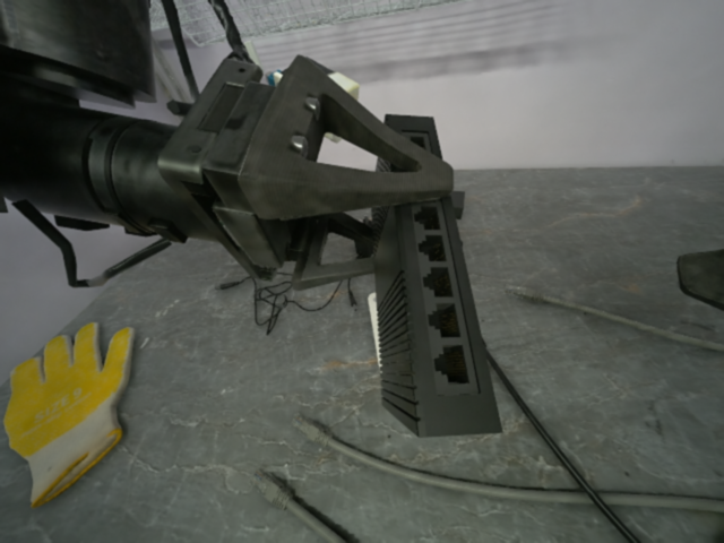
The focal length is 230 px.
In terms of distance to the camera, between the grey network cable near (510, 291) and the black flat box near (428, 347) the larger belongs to the grey network cable.
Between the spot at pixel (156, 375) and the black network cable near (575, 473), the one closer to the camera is the black network cable near (575, 473).
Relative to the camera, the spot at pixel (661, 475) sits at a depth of 19 cm.
